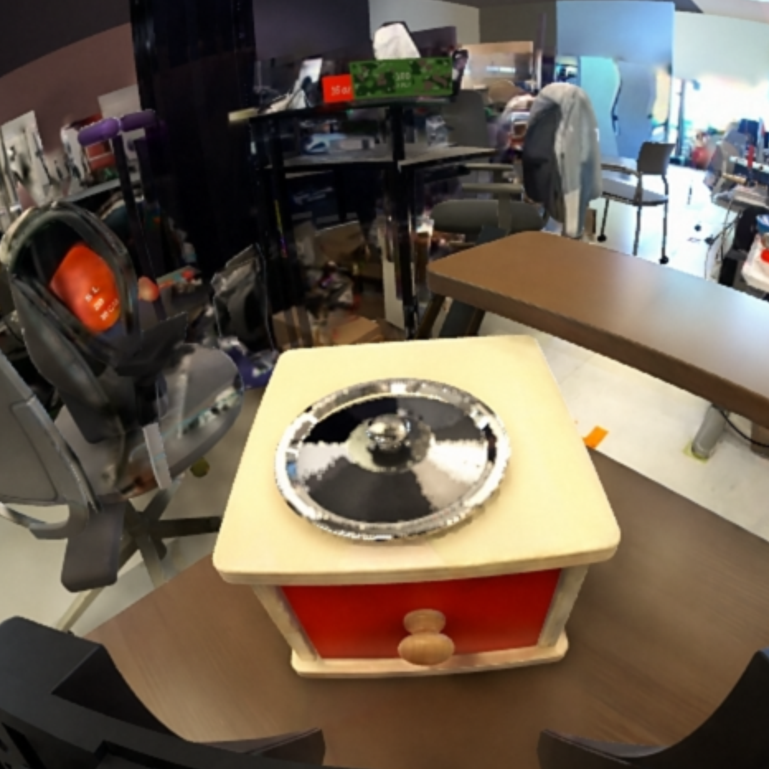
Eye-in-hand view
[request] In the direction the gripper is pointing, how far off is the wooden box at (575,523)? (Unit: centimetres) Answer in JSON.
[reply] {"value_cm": 4.7}
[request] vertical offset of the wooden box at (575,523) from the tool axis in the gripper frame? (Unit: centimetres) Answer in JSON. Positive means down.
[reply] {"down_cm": -6.0}
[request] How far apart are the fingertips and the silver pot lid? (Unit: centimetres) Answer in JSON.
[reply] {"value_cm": 11.5}
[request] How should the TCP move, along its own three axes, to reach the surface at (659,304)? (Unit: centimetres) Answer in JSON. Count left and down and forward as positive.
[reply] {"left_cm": -14.3, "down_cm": -14.6, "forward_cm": 17.1}
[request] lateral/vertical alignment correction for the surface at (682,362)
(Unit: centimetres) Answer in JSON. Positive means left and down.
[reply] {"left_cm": -12.6, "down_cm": -11.5}
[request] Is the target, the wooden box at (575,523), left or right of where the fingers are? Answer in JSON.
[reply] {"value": "right"}
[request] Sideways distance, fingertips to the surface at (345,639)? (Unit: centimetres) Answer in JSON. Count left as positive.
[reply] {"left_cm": 4.1}
